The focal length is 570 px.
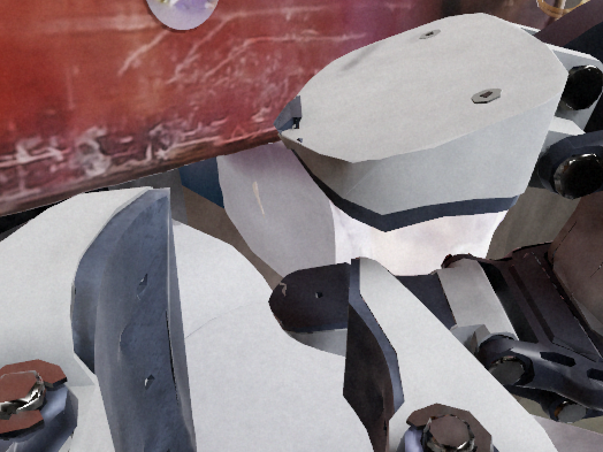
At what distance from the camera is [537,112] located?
0.250ft

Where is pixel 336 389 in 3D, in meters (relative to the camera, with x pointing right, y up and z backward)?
(0.021, -0.097, -0.338)

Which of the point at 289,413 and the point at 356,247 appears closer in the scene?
the point at 289,413

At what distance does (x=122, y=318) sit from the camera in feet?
0.241

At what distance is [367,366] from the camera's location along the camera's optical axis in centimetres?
8.6

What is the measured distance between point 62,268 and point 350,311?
0.043 metres

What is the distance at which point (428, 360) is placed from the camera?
0.077 m

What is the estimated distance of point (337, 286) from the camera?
13.0 centimetres

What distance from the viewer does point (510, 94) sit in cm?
8.1

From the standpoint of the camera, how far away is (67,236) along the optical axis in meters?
0.067

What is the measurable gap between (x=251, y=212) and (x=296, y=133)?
81.7 centimetres

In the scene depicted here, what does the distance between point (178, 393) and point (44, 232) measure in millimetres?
42

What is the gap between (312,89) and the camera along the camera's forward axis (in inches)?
4.57

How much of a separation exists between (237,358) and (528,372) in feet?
0.817

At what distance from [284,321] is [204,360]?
23.6 centimetres

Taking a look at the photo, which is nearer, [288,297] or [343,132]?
[343,132]

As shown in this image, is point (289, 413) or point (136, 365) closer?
point (136, 365)

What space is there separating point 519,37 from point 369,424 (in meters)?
0.070

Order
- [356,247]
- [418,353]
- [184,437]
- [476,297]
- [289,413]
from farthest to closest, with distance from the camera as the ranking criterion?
[356,247]
[289,413]
[476,297]
[184,437]
[418,353]

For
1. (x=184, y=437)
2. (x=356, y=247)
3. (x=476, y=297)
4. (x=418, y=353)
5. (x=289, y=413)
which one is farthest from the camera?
(x=356, y=247)

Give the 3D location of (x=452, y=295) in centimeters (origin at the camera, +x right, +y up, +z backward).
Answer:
(3.5, -1.6, -13.0)

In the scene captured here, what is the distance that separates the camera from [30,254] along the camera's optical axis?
6.4 cm

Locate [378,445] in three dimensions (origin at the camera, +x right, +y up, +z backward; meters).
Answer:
(0.011, -0.033, -0.086)
